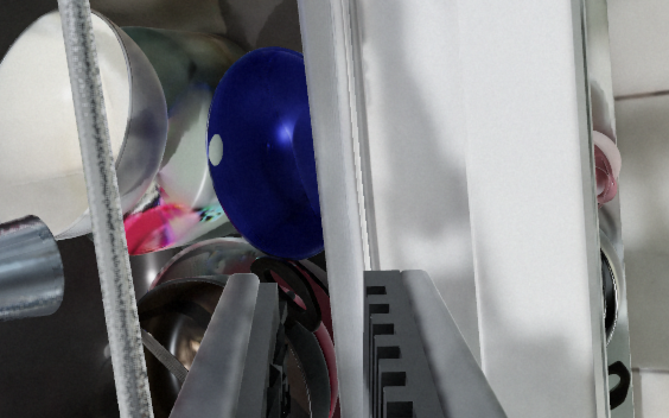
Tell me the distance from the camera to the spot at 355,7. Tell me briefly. Estimated at 26.4 centimetres.
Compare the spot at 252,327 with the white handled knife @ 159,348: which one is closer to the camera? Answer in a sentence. The spot at 252,327 is closest.
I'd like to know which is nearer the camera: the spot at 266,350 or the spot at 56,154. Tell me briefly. Going with the spot at 266,350.
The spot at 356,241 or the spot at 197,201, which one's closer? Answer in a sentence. That's the spot at 356,241.
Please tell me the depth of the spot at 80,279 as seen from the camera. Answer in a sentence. The spot at 80,279 sits about 52.5 centimetres away.
